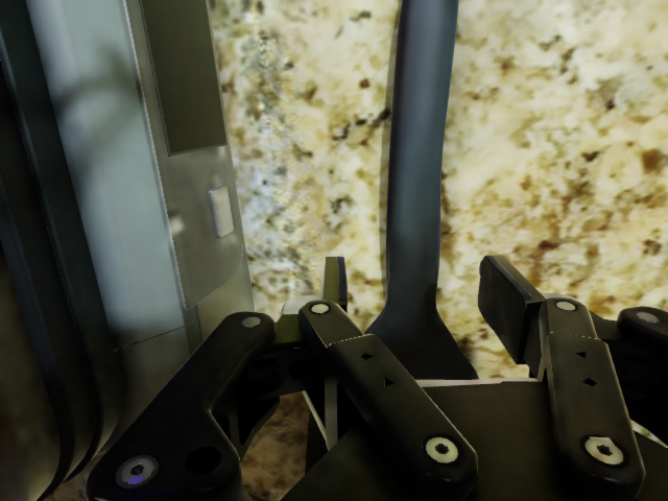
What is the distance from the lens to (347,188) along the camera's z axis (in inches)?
8.61

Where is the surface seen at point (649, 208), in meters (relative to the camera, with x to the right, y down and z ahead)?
(0.143, -0.019, 0.208)

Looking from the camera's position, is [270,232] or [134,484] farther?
[270,232]

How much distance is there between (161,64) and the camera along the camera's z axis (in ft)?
0.503

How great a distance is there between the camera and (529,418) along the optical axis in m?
0.088

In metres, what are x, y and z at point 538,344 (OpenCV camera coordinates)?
(0.057, 0.026, 0.127)

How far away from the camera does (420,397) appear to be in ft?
0.272

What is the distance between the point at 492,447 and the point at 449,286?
0.498 ft

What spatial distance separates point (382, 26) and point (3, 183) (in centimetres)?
15.3

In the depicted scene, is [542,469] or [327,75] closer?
[542,469]

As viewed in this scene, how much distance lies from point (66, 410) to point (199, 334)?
2.02 inches

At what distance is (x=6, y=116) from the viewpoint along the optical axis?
0.123m

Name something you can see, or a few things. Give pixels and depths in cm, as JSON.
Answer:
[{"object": "black spatula", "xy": [429, 65], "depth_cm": 18.2}]

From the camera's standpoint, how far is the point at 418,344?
0.763 ft

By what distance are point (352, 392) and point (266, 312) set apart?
0.159 meters

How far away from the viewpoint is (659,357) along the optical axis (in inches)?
4.54

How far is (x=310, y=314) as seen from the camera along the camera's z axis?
0.391 ft
